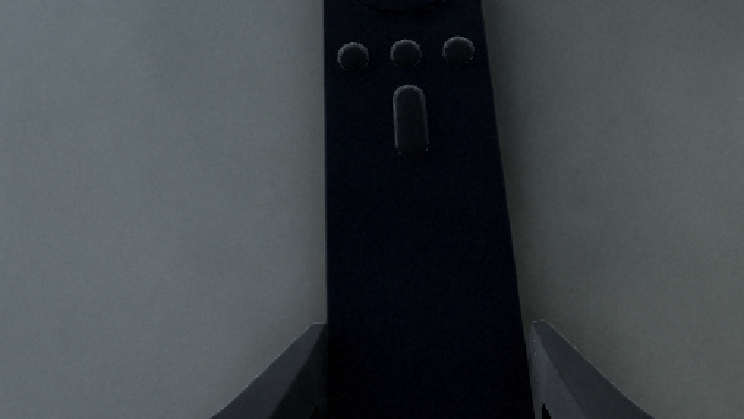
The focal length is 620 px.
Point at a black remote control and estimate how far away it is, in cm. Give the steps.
Pixel: (402, 318)
Endpoints: (325, 202), (506, 189)
Size in the image = sqrt((506 - 325)^2 + (202 - 189)^2) = 181 px
Physical size ≈ 3.6 cm
Distance = focal length * physical size / size in the image = 620 * 3.6 / 181 = 12.3 cm
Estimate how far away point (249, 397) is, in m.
0.083
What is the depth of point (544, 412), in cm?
10.3
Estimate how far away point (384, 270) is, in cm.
11.9
